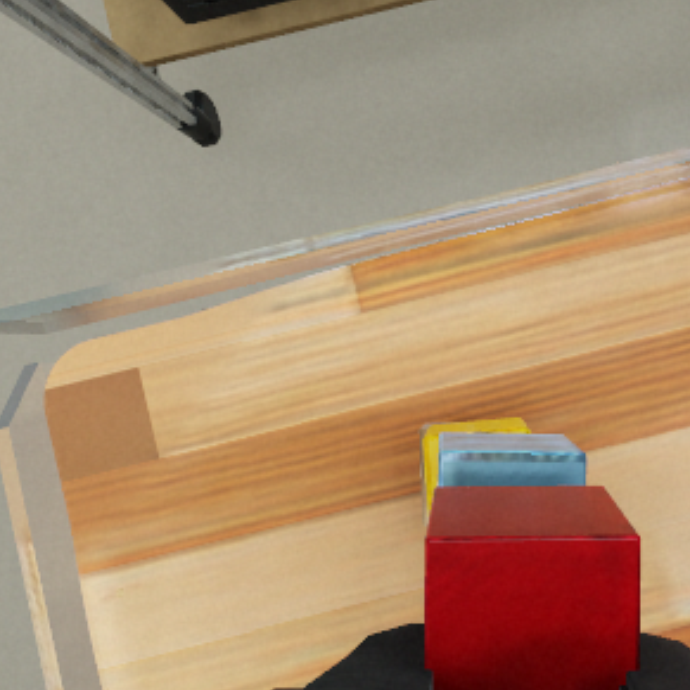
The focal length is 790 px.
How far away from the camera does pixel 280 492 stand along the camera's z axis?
26.6cm

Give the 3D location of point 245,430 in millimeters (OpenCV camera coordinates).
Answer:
(-30, 27, 269)

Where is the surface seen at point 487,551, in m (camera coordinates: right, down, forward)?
(0.019, 0.028, 0.106)

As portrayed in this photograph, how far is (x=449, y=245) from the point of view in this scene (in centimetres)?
25.5

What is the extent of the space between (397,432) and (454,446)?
0.336 ft

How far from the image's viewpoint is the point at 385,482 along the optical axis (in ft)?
0.850

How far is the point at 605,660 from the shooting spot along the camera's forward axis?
104 mm

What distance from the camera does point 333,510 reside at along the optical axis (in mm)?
263

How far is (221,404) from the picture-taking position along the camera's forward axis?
0.270 metres

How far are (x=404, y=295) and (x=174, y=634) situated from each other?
0.131m

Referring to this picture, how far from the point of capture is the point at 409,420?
10.14 inches

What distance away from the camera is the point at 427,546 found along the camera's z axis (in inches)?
4.21

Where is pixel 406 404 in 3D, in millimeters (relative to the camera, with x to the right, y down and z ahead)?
(21, 19, 258)

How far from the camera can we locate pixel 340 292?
262mm
